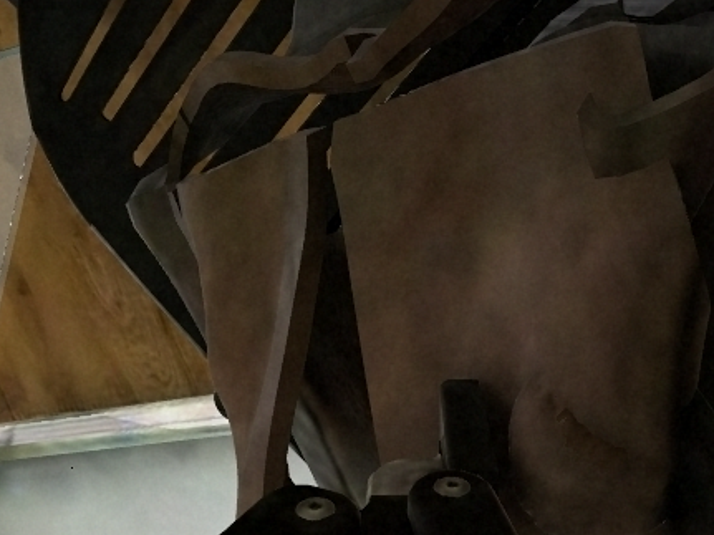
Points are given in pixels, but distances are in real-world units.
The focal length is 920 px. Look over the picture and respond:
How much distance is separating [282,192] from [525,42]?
9.75 inches

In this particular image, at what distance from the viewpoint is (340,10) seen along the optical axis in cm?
37.7

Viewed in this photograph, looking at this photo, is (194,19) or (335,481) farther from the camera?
(194,19)

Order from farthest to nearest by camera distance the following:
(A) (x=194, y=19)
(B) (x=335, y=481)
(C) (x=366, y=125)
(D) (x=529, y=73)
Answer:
(A) (x=194, y=19) > (B) (x=335, y=481) > (C) (x=366, y=125) > (D) (x=529, y=73)

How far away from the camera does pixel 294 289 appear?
21.2cm

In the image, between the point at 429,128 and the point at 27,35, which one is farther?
the point at 27,35

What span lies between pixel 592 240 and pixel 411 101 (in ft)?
0.209

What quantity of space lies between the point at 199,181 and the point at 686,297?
0.475 ft

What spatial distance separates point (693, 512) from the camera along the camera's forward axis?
5.60 inches

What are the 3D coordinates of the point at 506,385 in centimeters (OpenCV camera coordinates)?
(2.6, 2.1, 16.0)

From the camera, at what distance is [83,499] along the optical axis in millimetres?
1350

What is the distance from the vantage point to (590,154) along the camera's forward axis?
15.6 centimetres

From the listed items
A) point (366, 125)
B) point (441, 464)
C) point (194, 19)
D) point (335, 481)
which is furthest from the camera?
point (194, 19)

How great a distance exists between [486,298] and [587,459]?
38mm

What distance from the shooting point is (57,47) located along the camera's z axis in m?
0.487

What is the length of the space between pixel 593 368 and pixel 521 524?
1.19 inches

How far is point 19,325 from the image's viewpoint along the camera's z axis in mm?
1262

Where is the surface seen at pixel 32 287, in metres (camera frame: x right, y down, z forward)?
(-0.426, 0.027, 1.227)

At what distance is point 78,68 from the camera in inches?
42.13

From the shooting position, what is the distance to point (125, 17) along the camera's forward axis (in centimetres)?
47.0

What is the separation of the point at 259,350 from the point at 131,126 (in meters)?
0.293

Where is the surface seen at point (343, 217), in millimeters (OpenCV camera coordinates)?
(-3, -11, 208)

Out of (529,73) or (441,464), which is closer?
(441,464)
